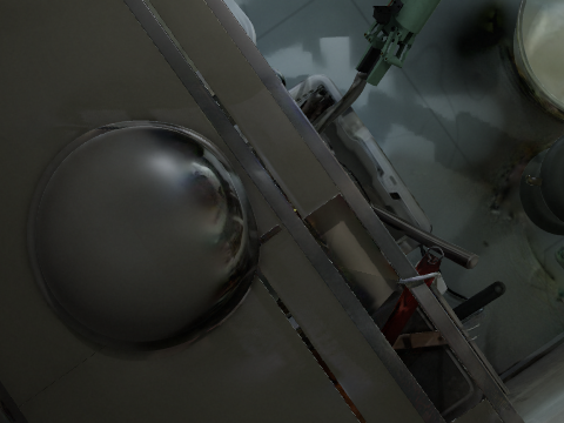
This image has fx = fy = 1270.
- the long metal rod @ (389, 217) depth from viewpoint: 2.23 meters
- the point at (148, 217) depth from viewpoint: 1.88 meters
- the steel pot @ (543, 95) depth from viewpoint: 2.85 meters
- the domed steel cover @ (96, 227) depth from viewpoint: 1.89 meters
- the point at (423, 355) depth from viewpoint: 2.22 meters
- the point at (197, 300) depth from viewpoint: 1.90 meters
